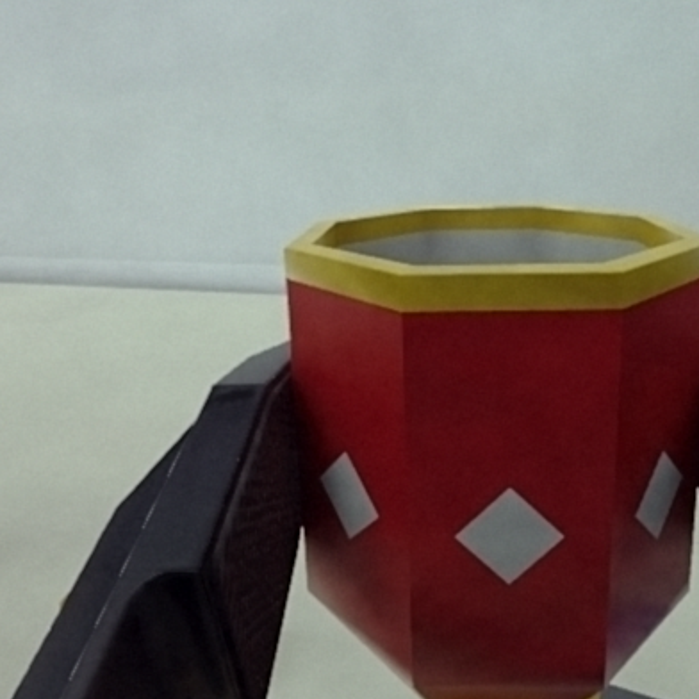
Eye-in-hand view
Could you tell me how far apart the red octagonal vessel at <435, 377> and point <150, 462> really are?
Options: 0.39 meters | 0.18 meters
-> 0.39 meters
The red octagonal vessel at <435, 377> — depth?
Options: 0.05 meters | 0.07 meters | 0.03 meters | 0.02 meters
-> 0.07 meters
What's the as-the-crow-flies distance from point <236, 223> to point <264, 616>?
Options: 0.74 meters | 0.39 meters
-> 0.74 meters
Camera distance of point <569, 382>?
Options: 0.06 meters | 0.04 meters
-> 0.06 meters
In this picture, how far from the camera is point <236, 223>?
Options: 0.16 meters | 0.28 meters | 0.46 meters | 0.78 meters
-> 0.78 meters
